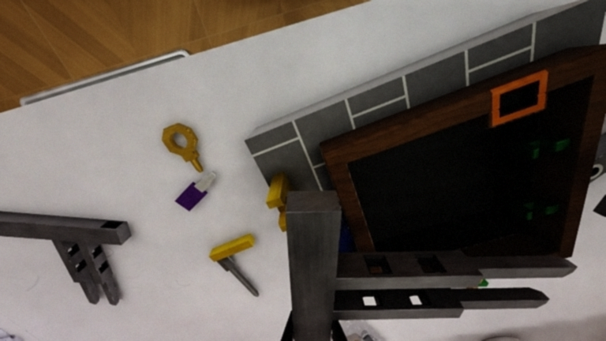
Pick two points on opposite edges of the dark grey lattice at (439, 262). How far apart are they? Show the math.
True size ≈ 12.9 cm
Endpoints: (288, 266), (568, 260)
Apparent size = sqrt((568 - 288)^2 + (266 - 260)^2) = 280 px
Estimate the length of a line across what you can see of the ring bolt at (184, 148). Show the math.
True size ≈ 2.2 cm
Endpoints: (176, 154), (197, 140)
Apparent size = sqrt((197 - 176)^2 + (154 - 140)^2) = 25 px
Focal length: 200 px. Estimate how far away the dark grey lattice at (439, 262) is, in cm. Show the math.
Distance = focal length * true size / apparent size = 200 * 12.9 / 280 = 9.2 cm
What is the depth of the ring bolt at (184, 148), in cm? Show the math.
Distance = focal length * true size / apparent size = 200 * 2.2 / 25 = 17.6 cm
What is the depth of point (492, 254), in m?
0.17
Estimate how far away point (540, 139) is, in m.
0.13
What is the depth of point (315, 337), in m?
0.11
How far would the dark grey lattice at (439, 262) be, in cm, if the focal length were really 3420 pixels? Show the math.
Distance = focal length * true size / apparent size = 3420 * 12.9 / 280 = 157.6 cm
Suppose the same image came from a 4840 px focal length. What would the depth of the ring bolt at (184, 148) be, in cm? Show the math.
Distance = focal length * true size / apparent size = 4840 * 2.2 / 25 = 425.9 cm
